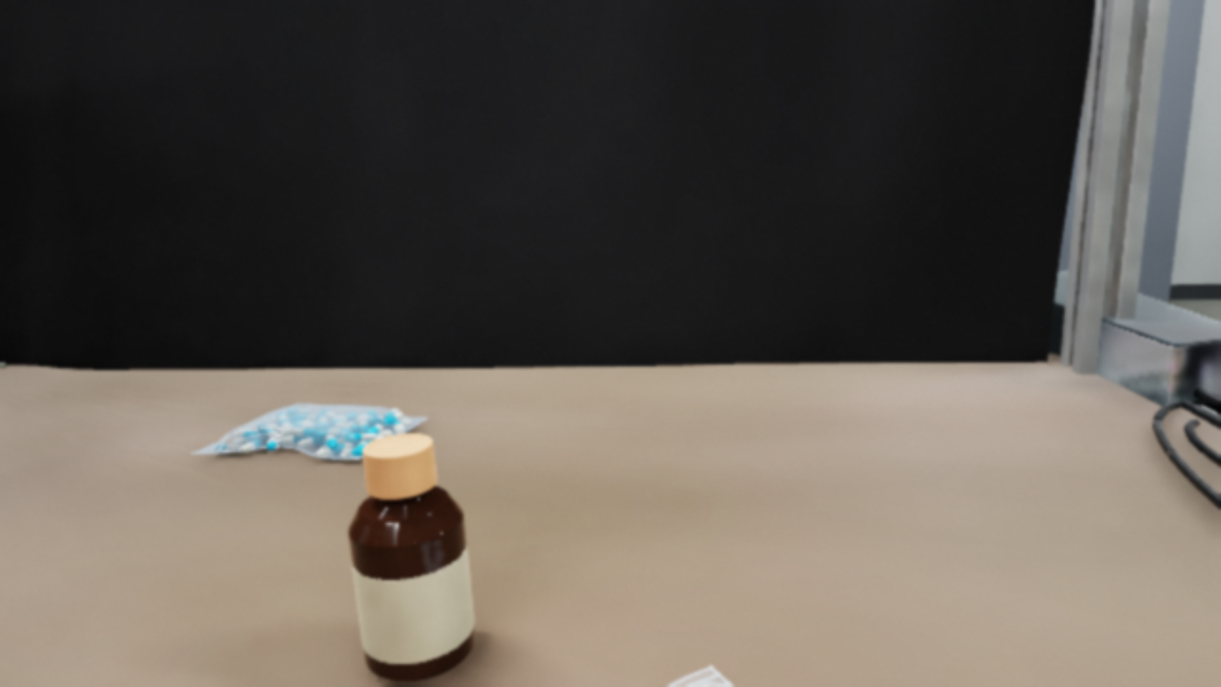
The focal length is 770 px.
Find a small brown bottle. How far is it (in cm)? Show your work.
Pixel: (416, 577)
Edges: (402, 498), (423, 678)
Size in the image = √((423 − 402)² + (678 − 498)²) = 181 px
Physical size ≈ 7.0 cm
Distance = focal length × physical size ÷ size in the image = 770 × 7.0 ÷ 181 = 29.8 cm
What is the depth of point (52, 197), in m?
0.808
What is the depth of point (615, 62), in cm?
68.6
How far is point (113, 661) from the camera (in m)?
0.317
